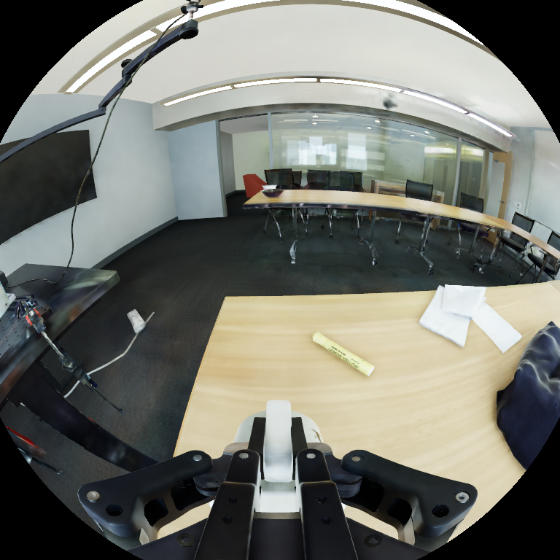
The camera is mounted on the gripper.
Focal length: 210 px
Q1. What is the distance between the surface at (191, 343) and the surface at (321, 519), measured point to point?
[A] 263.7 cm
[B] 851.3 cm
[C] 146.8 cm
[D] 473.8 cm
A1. C

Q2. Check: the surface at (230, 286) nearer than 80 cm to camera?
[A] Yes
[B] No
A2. B

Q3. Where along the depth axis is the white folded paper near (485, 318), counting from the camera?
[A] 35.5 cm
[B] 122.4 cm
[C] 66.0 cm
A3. A

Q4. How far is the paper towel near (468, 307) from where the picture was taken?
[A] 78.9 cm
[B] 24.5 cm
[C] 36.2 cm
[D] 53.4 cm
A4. C

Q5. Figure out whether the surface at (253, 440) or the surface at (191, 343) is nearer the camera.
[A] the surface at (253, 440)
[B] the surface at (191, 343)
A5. A

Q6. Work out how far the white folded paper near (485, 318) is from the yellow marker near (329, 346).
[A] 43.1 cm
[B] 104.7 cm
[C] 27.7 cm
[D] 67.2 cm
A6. A

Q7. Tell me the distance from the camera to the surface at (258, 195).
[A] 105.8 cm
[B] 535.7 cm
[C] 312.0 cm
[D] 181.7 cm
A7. D

